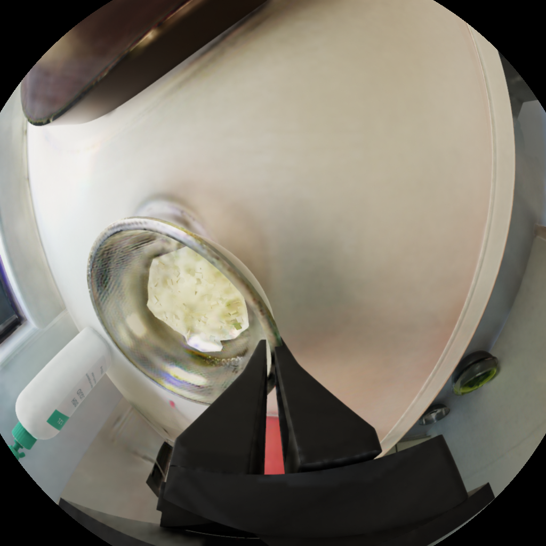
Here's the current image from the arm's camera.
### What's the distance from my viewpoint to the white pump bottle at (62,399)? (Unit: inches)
6.4 inches.

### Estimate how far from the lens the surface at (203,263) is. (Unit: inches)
4.7 inches.

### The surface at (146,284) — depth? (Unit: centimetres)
14.4 centimetres.

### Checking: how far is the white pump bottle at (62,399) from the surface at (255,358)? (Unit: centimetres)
32.5 centimetres.

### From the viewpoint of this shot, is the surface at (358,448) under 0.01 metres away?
No.

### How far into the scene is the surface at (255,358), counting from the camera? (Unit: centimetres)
8.7 centimetres.

